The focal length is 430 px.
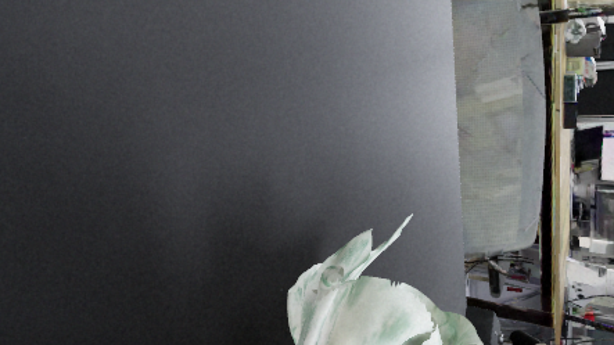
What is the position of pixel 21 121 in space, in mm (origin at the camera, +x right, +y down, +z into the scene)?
(-84, -15, 125)

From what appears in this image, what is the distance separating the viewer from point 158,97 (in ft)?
0.54

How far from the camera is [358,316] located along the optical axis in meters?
0.12

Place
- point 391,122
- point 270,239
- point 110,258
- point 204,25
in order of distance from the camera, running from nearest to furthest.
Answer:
1. point 110,258
2. point 204,25
3. point 270,239
4. point 391,122

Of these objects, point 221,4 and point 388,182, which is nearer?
point 221,4

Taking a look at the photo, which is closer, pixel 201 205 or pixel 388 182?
pixel 201 205

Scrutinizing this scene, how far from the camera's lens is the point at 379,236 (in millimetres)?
356

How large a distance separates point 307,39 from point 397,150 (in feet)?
0.54

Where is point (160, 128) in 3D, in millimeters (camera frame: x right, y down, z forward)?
(-57, -18, 167)

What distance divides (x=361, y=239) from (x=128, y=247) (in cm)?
8.5

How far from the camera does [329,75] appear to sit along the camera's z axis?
27.4 cm

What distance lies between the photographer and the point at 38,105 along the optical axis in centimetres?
12.9

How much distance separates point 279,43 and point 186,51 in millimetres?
66

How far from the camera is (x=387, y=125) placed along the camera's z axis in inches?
14.14

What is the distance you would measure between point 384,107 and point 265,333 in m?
0.20

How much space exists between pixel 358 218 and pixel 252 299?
0.12 meters

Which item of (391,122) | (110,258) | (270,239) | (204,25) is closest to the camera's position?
(110,258)

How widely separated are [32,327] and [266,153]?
12.4cm

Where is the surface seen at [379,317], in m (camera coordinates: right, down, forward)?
(0.019, 0.038, 0.119)

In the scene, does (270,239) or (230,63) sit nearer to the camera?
(230,63)

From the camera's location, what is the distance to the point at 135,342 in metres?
0.17

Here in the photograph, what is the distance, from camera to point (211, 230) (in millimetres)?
195

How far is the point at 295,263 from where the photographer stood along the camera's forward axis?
25.5 centimetres
